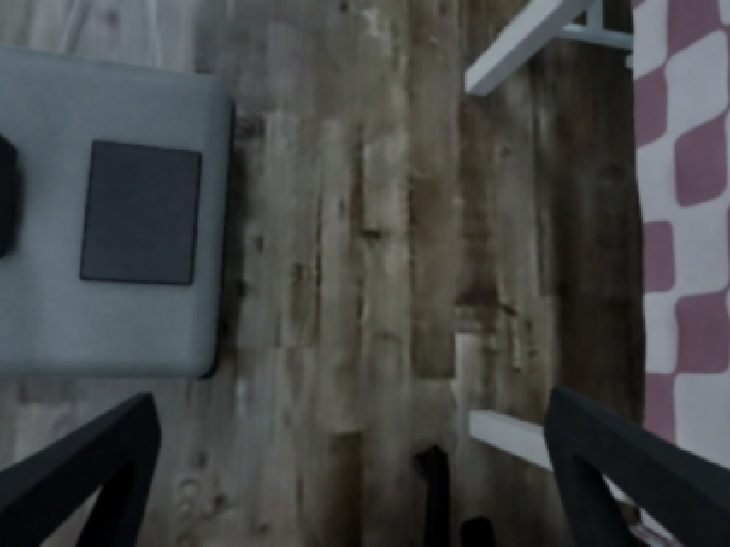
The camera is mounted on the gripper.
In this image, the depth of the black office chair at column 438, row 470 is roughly 0.93 meters.
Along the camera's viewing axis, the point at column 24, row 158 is 0.70 meters out.
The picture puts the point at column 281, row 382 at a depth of 0.96 meters.
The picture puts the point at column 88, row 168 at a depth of 0.72 meters.
